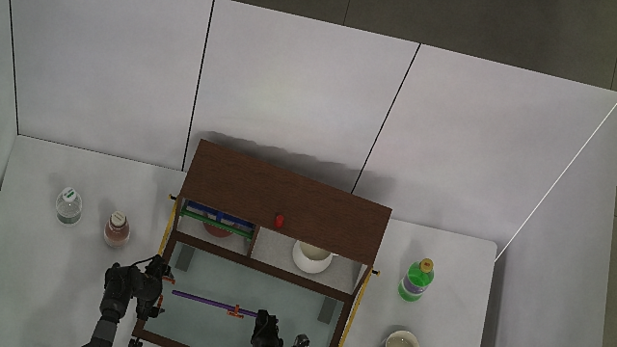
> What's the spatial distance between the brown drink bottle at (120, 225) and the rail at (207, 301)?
around 0.9 ft
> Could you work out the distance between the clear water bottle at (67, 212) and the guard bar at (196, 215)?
around 1.0 ft
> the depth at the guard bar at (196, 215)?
around 14.8 ft
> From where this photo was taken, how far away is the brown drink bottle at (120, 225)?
around 14.9 ft
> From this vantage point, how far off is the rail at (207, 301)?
around 14.7 ft
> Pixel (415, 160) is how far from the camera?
around 14.4 ft
